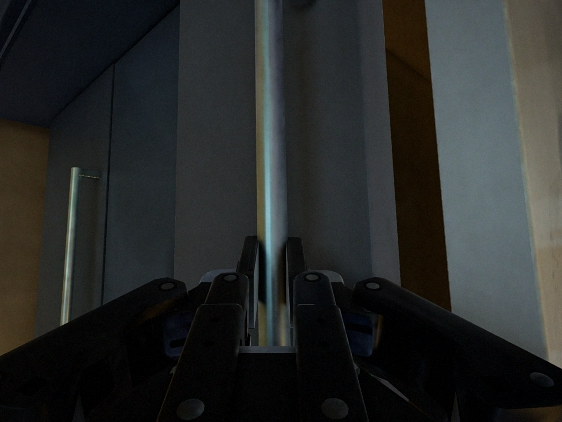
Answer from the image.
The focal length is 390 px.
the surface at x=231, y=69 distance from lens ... 24.8 centimeters
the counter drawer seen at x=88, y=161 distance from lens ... 61.9 centimeters
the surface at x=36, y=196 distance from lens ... 82.8 centimeters
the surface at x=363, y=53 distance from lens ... 17.9 centimeters
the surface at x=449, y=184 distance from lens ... 19.4 centimeters
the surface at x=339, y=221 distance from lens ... 17.7 centimeters
